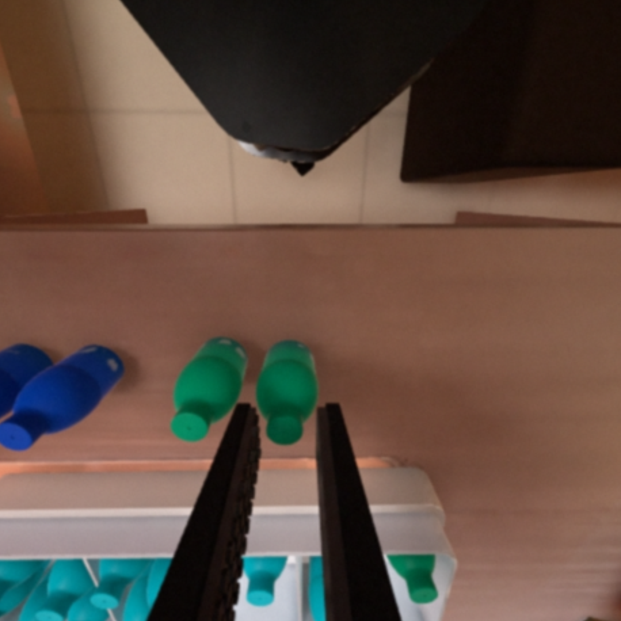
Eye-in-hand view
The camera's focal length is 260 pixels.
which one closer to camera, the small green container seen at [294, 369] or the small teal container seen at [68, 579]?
the small green container
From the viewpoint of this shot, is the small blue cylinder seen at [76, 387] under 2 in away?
no
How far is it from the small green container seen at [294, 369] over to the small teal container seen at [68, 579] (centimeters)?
16.1 cm
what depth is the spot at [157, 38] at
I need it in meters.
0.301 m
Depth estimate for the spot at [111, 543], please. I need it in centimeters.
13.0 cm
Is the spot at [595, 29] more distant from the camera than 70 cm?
no
